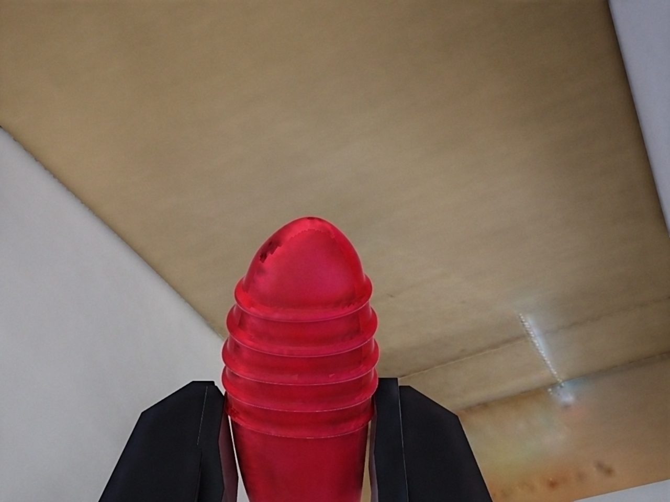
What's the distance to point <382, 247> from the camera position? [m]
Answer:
Roughly 0.22 meters
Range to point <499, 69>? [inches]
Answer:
Roughly 7 inches
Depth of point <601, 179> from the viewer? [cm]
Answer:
Roughly 20 centimeters
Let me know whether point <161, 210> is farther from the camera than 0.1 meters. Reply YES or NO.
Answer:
YES
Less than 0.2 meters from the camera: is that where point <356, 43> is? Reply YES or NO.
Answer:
YES
